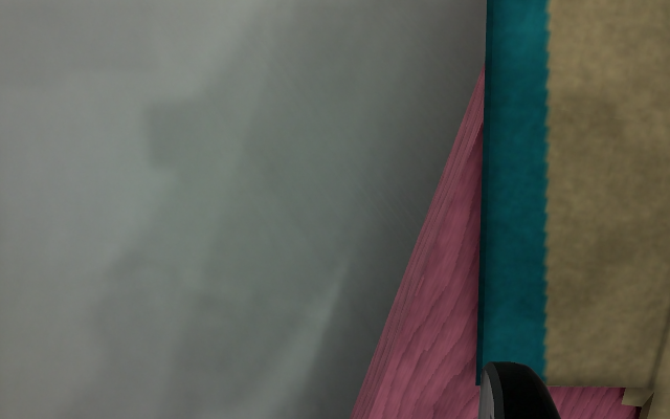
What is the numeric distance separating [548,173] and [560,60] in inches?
1.11

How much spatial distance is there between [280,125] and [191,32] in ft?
0.139

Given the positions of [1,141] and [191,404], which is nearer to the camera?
[1,141]

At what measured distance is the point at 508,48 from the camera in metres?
0.190

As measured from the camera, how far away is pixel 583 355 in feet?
0.691

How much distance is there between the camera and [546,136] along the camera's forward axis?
0.642ft

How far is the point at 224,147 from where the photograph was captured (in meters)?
0.270

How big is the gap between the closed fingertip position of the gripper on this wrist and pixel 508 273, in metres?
0.086

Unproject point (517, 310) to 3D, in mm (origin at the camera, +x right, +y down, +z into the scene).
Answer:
(48, 27, 207)

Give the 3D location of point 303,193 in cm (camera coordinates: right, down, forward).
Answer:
(-1.1, -0.6, 27.5)

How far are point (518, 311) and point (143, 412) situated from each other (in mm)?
155

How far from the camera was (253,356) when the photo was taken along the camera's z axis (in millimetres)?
289

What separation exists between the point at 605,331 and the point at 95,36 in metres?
0.183

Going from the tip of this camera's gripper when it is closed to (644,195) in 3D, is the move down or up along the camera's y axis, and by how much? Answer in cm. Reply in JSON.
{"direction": "up", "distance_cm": 3.3}

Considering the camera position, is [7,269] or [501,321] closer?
[501,321]

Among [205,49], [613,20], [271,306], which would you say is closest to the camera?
[613,20]

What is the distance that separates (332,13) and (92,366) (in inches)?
6.03

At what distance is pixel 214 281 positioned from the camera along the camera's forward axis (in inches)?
11.08

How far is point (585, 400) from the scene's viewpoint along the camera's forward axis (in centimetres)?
21.9

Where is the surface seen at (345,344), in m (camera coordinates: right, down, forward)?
(0.004, 0.050, 0.290)

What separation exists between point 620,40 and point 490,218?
0.053 m

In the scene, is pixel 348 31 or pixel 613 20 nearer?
pixel 613 20

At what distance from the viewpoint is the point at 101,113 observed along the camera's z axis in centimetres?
26.5

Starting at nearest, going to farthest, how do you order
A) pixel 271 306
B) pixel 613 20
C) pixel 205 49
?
pixel 613 20, pixel 205 49, pixel 271 306

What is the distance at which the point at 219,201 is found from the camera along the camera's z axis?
0.901 ft

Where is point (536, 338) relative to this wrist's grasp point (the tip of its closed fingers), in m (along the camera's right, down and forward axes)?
(0.008, 0.005, 0.090)

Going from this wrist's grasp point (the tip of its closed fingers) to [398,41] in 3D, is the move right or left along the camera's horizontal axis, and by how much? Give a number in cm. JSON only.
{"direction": "left", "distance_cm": 2.4}
